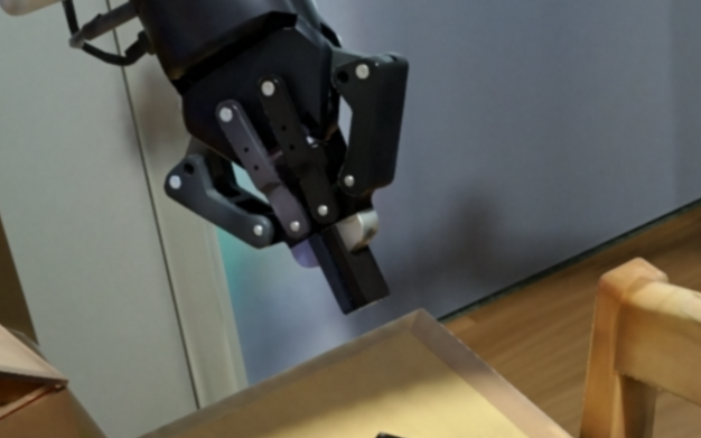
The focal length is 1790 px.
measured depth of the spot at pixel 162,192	199cm
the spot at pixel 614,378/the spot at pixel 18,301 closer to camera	the spot at pixel 614,378
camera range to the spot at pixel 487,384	113cm
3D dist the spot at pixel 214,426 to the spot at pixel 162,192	88cm
